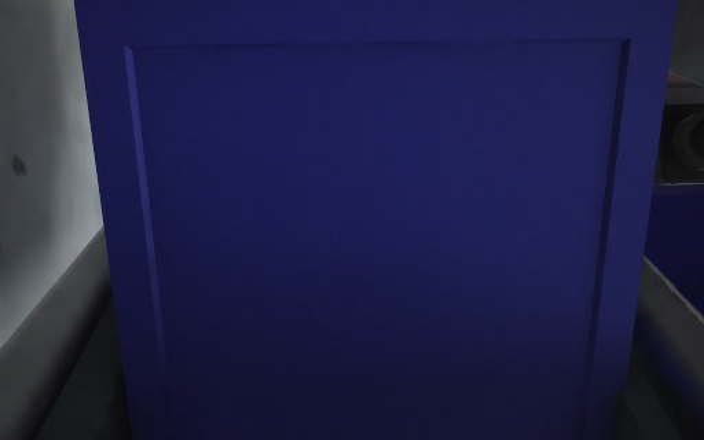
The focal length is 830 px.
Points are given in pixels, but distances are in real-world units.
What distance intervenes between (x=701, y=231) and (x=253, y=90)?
19.1cm

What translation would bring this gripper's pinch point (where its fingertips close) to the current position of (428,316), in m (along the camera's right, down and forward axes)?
(0.004, -0.002, -0.034)

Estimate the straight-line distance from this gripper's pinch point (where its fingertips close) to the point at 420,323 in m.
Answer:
0.034

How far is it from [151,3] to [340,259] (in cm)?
1.7

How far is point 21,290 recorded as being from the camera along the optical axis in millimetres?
204

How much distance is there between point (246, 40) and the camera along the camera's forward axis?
4.1cm

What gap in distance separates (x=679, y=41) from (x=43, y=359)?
0.192m

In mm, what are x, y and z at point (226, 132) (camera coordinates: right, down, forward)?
(-7, -5, 43)

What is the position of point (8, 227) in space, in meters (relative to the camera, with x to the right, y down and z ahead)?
(-0.082, 0.002, 0.198)

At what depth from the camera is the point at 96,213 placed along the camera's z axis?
0.849 ft

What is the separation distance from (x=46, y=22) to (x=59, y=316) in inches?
7.37

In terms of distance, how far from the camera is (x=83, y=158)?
0.248 meters

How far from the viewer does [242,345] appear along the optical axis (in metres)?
0.048

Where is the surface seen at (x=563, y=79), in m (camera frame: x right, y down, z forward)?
(0.011, -0.007, 0.043)

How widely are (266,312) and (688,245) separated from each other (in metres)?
0.186

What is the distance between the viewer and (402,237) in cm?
4.6

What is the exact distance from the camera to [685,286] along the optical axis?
0.700 feet

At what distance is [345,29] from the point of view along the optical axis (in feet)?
0.135

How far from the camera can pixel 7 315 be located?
0.643 feet

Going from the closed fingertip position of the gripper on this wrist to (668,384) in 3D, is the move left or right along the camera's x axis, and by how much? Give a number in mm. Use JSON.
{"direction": "right", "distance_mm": 18}
